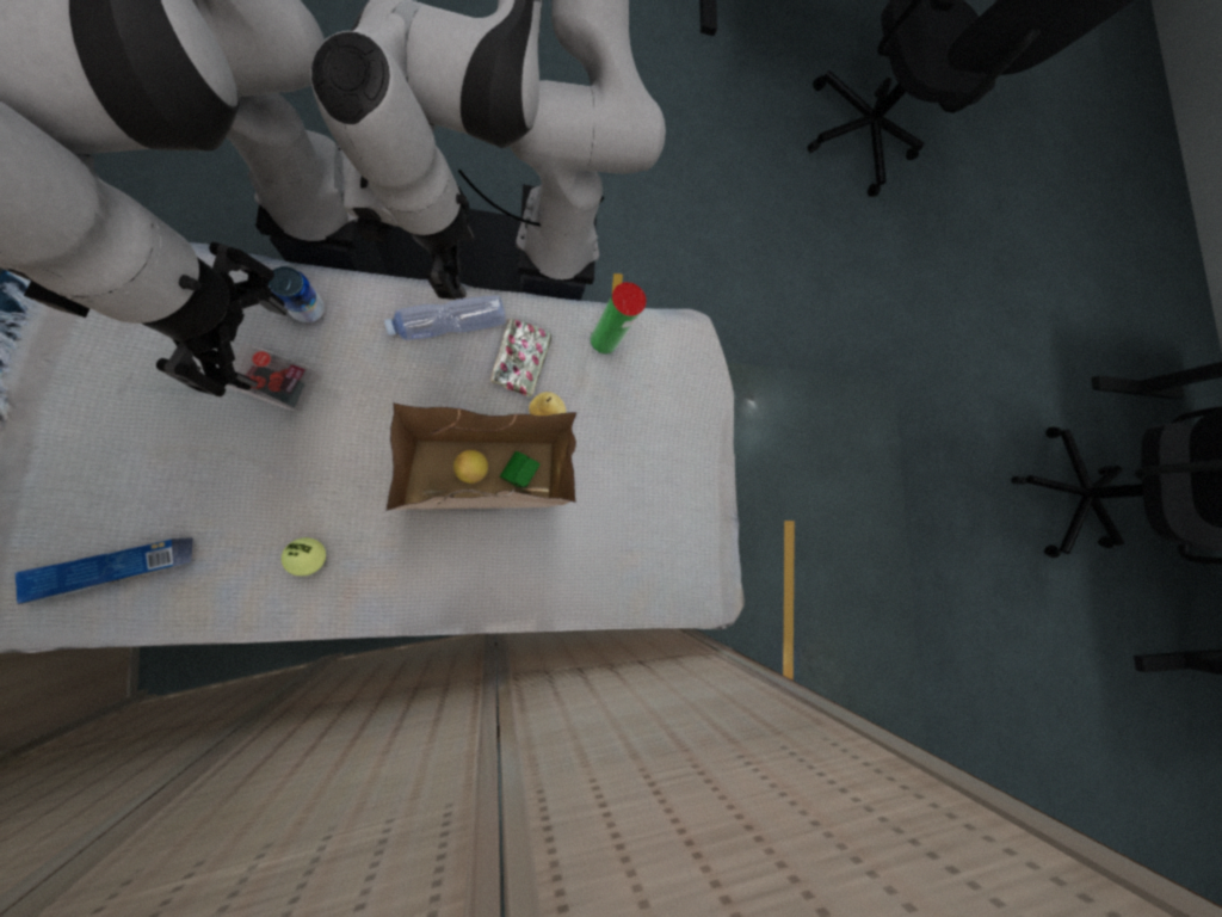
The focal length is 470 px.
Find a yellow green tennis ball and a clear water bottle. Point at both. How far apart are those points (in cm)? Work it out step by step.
Yellow green tennis ball: at (300, 551), depth ≈ 81.8 cm
Clear water bottle: at (440, 315), depth ≈ 94.6 cm
Gap across the image ≈ 48.6 cm
Depth gap = 94.6 - 81.8 = 12.8 cm
Straight-line distance = sqrt(gap across the image^2 + depth gap^2) = sqrt(48.6^2 + 12.8^2) = 50.3 cm
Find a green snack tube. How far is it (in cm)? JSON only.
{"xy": [609, 328], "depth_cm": 96.1}
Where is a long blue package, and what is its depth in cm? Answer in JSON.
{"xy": [42, 586], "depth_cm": 74.1}
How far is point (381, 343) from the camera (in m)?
0.962
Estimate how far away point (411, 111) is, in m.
0.437
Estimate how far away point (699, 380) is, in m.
1.130
